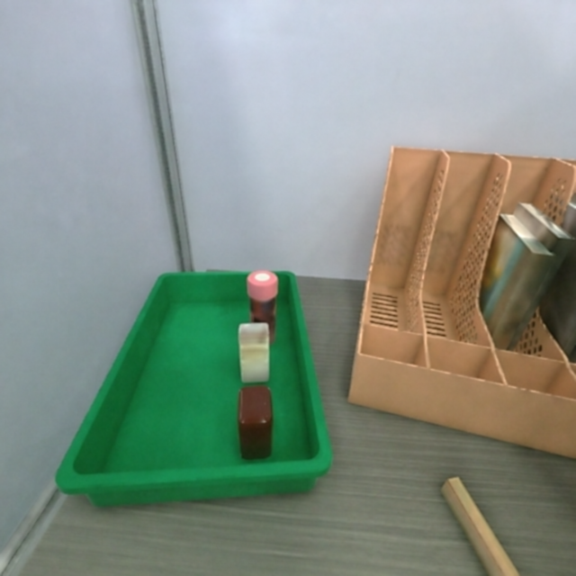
the light orange organizer located at (429, 376) / the small pale box located at (259, 368) distance (inches) = 8.4
sensor-to-small pale box located at (259, 368) distance (inches) = 16.9
true distance the dark reddish-brown block located at (250, 430) to the spot at pixel (480, 295) (inches) = 15.9
